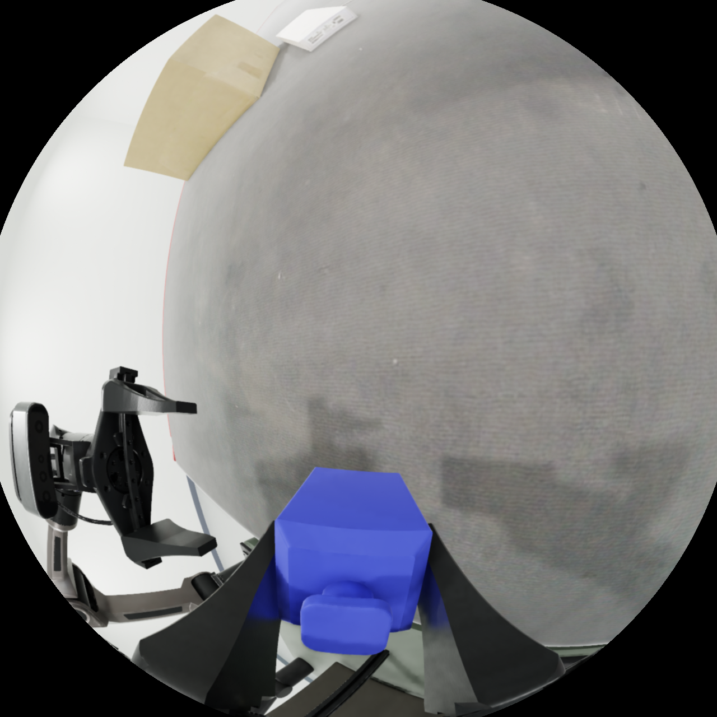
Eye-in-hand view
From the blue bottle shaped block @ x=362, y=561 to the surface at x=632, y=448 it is 19.6 centimetres.
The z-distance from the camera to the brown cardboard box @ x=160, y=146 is 45.1 centimetres.
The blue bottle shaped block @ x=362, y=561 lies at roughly 5.5 centimetres from the camera.
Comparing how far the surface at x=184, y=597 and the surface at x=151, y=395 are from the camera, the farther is the surface at x=184, y=597.
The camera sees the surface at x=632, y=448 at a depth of 10.1 centimetres.
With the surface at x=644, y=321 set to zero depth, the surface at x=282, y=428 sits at 21.2 centimetres.
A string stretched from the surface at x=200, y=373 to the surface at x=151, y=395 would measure 36.2 centimetres.
